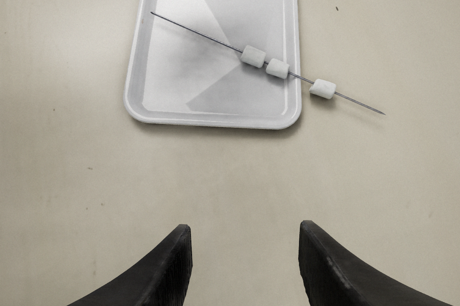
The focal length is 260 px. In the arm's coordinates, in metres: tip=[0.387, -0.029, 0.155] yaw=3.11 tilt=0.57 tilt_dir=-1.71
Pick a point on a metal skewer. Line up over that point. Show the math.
Metal skewer: pixel (204, 35)
Spot straight below the gripper: (234, 231)
Error right in the picture: about -0.035 m
Error up in the picture: about 0.219 m
Picture right, in the arm's axes = (cos(yaw), sin(yaw)) = (cos(3.11), sin(3.11)) = (-1.000, 0.032)
Picture up, in the arm's axes = (-sin(yaw), cos(yaw)) = (-0.032, -1.000)
Move = error right * picture right + error up * picture up = -0.035 * (-1.000, 0.032) + 0.219 * (-0.032, -1.000) = (0.028, -0.220) m
Goal = tip + move = (0.387, -0.029) + (0.028, -0.220) = (0.415, -0.249) m
Distance to move = sqrt(0.028^2 + (-0.220)^2) = 0.222 m
Lined up to begin with (within 0.02 m)? 0.222 >= 0.02, so no
